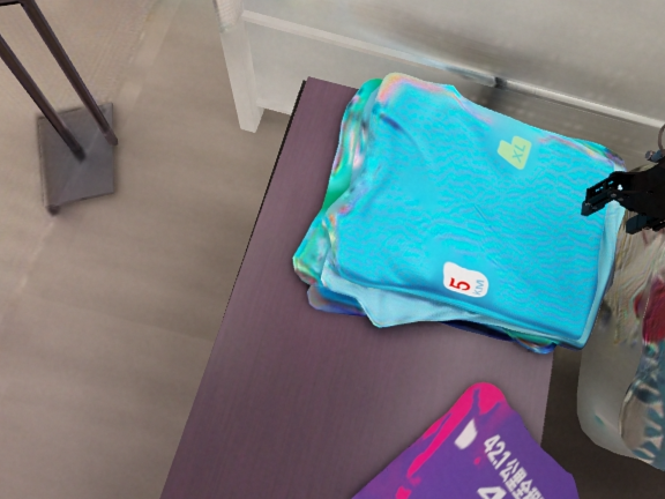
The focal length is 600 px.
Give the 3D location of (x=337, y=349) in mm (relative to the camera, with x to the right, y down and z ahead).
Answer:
(7, 118, 714)

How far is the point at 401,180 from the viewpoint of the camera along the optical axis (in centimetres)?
74.9

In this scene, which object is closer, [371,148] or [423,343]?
[423,343]

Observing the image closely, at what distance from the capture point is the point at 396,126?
77.3 cm

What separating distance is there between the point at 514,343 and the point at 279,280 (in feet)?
0.97

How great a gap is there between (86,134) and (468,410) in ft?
3.89

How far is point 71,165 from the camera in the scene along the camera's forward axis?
1.45 meters

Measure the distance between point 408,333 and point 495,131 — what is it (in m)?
0.28

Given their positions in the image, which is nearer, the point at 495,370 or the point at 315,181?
the point at 495,370

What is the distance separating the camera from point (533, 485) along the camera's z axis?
65.6 cm

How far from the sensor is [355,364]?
70.8cm

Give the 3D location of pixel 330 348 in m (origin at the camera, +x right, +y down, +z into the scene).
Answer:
(-0.002, 0.117, 0.714)

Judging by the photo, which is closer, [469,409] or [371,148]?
[469,409]

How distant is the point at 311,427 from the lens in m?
0.68

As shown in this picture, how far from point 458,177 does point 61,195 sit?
1.03m

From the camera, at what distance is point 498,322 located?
0.70 metres

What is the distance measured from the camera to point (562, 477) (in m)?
0.66
